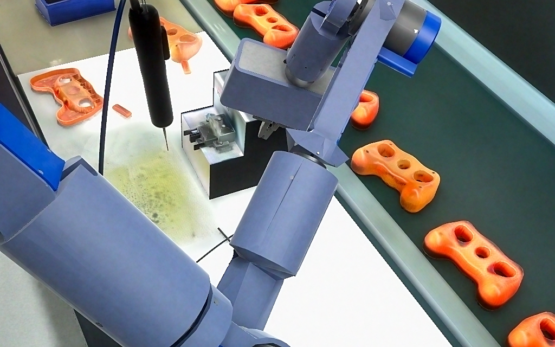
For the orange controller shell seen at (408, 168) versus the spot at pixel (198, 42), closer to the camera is the orange controller shell seen at (408, 168).
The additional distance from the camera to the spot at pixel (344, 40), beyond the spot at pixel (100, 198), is 247 mm.
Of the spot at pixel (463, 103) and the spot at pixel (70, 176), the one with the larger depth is the spot at pixel (463, 103).
